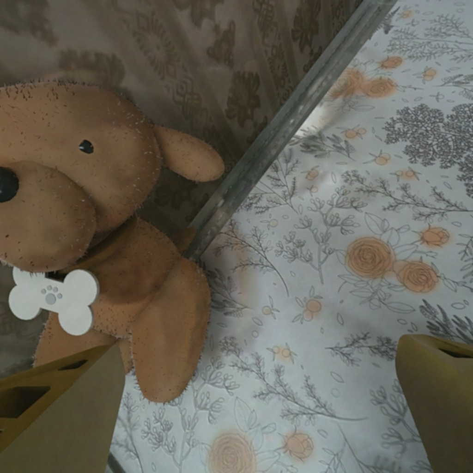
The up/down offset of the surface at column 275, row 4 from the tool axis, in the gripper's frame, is 5.6 inches up.
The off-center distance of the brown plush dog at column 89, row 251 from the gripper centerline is 4.0 inches left.
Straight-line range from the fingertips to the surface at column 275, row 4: 16.6 inches.
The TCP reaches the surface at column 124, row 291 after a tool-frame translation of 3.4 inches left, 2.7 inches down and 4.8 inches forward.
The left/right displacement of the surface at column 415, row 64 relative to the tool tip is 7.5 inches right.
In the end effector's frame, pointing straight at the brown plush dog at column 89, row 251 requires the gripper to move down.
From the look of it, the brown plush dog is 8.3 inches from the camera.
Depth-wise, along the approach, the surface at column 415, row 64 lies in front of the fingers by 13.6 inches.
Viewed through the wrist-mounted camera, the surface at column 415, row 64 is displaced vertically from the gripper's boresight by 3.1 inches up.
